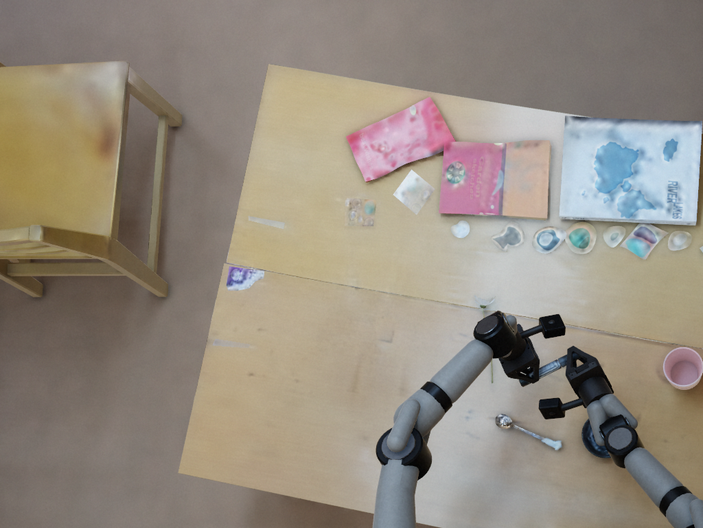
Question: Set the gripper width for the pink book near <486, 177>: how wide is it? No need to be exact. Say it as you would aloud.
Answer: sixteen centimetres

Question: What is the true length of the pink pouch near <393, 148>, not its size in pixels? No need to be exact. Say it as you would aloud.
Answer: twenty centimetres

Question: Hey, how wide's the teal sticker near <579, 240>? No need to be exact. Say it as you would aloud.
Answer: six centimetres

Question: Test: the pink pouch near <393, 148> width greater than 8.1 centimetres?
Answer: yes

